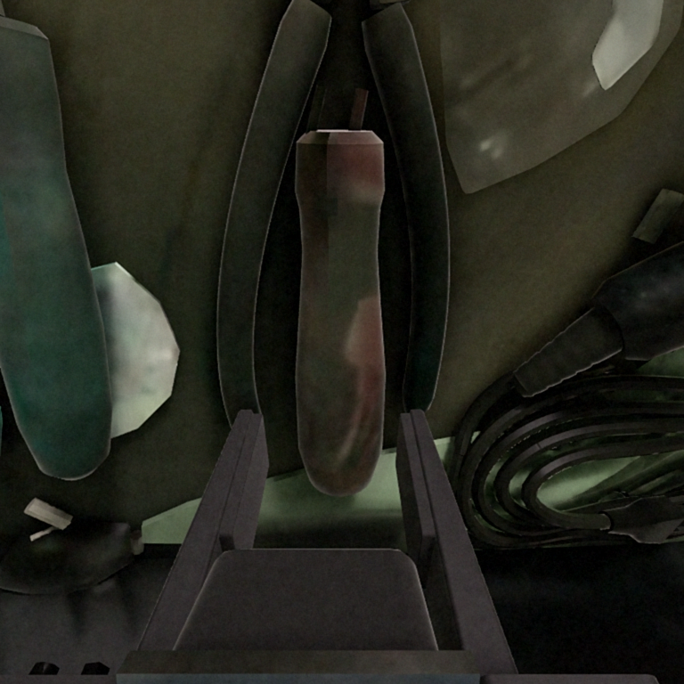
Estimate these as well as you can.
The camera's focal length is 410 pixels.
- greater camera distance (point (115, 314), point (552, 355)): point (552, 355)
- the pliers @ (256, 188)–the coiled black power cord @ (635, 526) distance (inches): 8.7
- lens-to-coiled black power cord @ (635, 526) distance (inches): 7.6
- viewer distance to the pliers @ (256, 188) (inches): 4.3
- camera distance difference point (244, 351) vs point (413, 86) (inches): 1.1
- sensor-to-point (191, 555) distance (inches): 3.4
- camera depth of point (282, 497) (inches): 7.1
